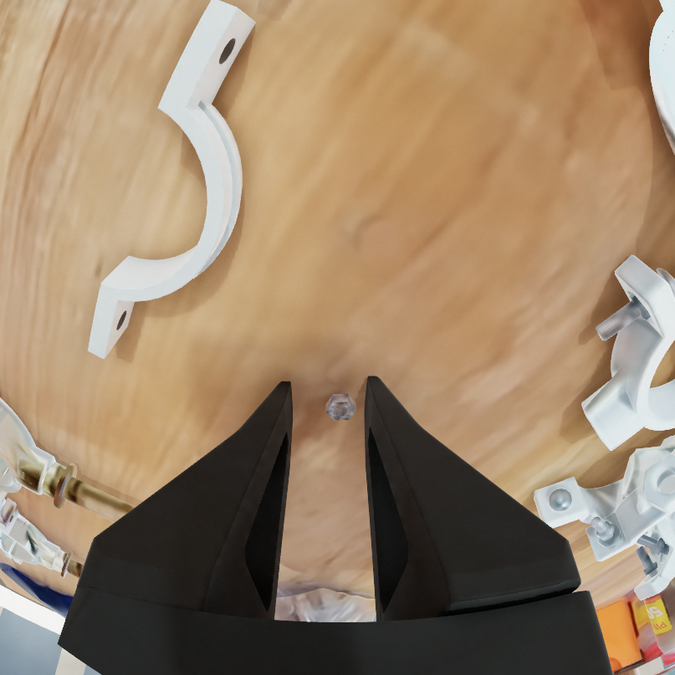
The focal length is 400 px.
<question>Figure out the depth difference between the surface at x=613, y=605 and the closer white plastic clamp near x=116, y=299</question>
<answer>Around 9.9in.</answer>
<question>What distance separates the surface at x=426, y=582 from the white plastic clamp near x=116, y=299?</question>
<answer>Around 3.2in.</answer>
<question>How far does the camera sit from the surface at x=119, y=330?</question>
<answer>Around 3.7in.</answer>
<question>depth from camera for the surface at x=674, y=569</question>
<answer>Around 4.4in.</answer>
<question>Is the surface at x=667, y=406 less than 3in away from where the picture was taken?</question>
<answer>No.</answer>
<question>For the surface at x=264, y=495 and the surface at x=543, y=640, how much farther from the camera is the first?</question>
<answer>Around 2.5in.</answer>
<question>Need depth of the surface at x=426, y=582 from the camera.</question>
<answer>Around 1.8in.</answer>
